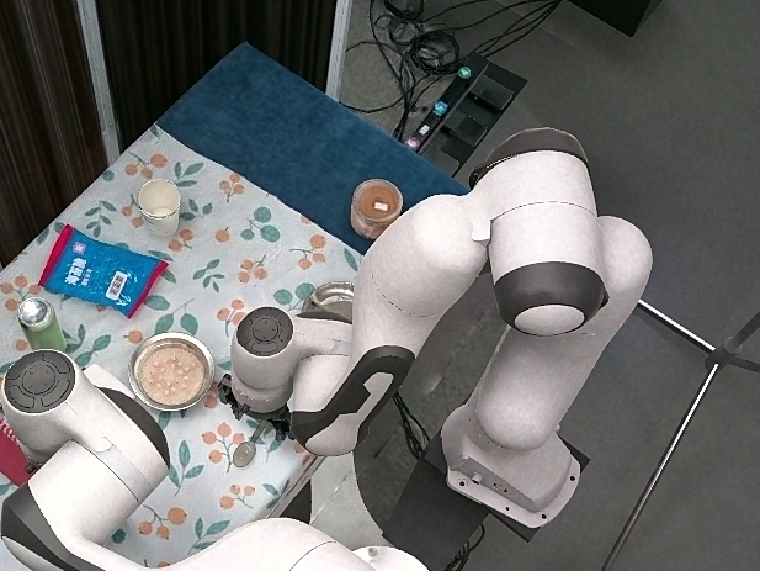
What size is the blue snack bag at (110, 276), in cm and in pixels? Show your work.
Physical size ≈ 17.8 cm
Opposite edges: (50, 253), (149, 291)
Apparent size = √((149 - 50)² + (291 - 253)²) = 106 px
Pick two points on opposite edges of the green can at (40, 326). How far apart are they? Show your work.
Physical size ≈ 5.4 cm
Opposite edges: (23, 333), (57, 321)
Apparent size = √((57 - 23)² + (333 - 321)²) = 36 px
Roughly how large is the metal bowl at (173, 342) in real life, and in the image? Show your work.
Physical size ≈ 13.6 cm
Opposite edges: (128, 371), (215, 371)
Apparent size = 215 - 128 = 87 px
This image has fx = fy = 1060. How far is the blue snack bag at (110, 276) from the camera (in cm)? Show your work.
Distance = focal length × physical size / apparent size = 1060 × 17.8 / 106 = 178.0 cm
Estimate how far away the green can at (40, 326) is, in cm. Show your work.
Distance = focal length × physical size / apparent size = 1060 × 5.4 / 36 = 159.0 cm
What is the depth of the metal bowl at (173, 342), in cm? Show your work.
Distance = focal length × physical size / apparent size = 1060 × 13.6 / 87 = 165.7 cm
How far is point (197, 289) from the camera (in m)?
1.77
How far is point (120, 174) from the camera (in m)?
1.85
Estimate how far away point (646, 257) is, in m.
1.10
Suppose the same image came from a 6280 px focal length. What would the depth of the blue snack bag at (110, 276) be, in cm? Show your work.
Distance = focal length × physical size / apparent size = 6280 × 17.8 / 106 = 1054.6 cm
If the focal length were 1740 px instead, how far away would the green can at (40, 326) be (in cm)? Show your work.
Distance = focal length × physical size / apparent size = 1740 × 5.4 / 36 = 261.0 cm
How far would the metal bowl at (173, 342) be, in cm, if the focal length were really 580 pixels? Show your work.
Distance = focal length × physical size / apparent size = 580 × 13.6 / 87 = 90.7 cm
